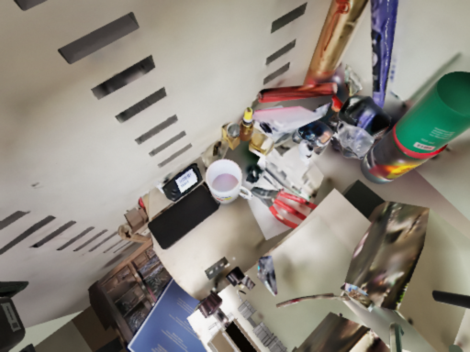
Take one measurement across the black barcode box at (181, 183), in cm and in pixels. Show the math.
Actual size ≈ 10.4 cm
Edges: (162, 193), (201, 174)
Apparent size = sqrt((201 - 162)^2 + (193 - 174)^2) = 43 px
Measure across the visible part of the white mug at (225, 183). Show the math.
Actual size ≈ 7.8 cm
Edges: (210, 191), (241, 176)
Apparent size = sqrt((241 - 210)^2 + (191 - 176)^2) = 34 px
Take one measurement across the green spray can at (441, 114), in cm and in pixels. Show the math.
Actual size ≈ 8.8 cm
Edges: (422, 95), (461, 133)
Apparent size = sqrt((461 - 422)^2 + (133 - 95)^2) = 54 px
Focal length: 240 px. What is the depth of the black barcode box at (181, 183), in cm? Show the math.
Distance from the camera = focal length * actual size / apparent size = 240 * 10.4 / 43 = 58.0 cm
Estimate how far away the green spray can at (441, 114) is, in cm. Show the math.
Distance from the camera = focal length * actual size / apparent size = 240 * 8.8 / 54 = 39.1 cm
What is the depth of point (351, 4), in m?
0.458
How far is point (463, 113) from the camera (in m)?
0.367
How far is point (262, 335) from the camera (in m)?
0.431
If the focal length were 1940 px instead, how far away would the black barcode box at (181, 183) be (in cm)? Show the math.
Distance from the camera = focal length * actual size / apparent size = 1940 * 10.4 / 43 = 469.2 cm
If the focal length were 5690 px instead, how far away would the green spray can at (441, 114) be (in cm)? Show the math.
Distance from the camera = focal length * actual size / apparent size = 5690 * 8.8 / 54 = 927.3 cm
